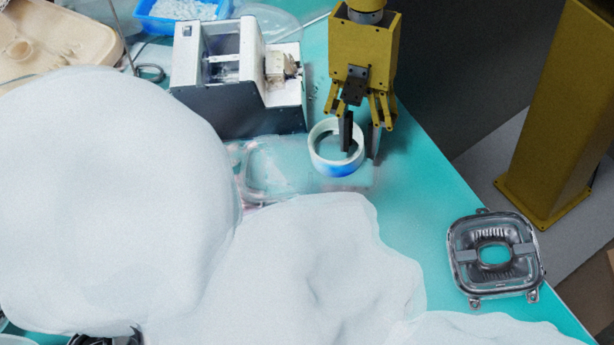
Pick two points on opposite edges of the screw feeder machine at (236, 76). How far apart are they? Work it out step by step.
Physical size ~ 20.5 cm
Endpoints: (170, 82), (304, 71)
Apparent size = sqrt((304 - 170)**2 + (82 - 71)**2) = 134 px
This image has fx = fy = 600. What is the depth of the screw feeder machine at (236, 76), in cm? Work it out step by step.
Distance = focal length * physical size / apparent size = 600 * 20.5 / 134 = 91.8 cm
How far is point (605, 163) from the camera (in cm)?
171.2
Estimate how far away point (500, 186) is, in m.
1.681
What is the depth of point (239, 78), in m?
0.837
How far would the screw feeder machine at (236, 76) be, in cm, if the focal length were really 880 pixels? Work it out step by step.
Distance = focal length * physical size / apparent size = 880 * 20.5 / 134 = 134.6 cm
